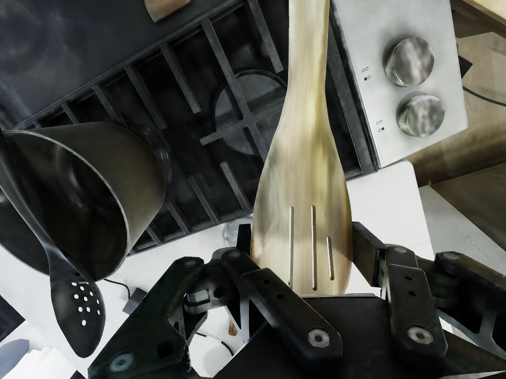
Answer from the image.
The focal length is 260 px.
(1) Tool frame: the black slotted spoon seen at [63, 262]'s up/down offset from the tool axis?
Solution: 9.0 centimetres down
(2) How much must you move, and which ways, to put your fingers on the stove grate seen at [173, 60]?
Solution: 12.4 centimetres to the left, 14.6 centimetres up, 20.5 centimetres forward
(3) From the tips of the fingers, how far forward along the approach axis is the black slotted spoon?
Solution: around 12.7 centimetres
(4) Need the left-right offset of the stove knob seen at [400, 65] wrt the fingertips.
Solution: 15.1 centimetres to the right
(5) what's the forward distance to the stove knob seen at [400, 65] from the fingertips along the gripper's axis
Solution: around 18.0 centimetres
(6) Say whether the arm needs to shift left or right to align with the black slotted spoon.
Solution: left
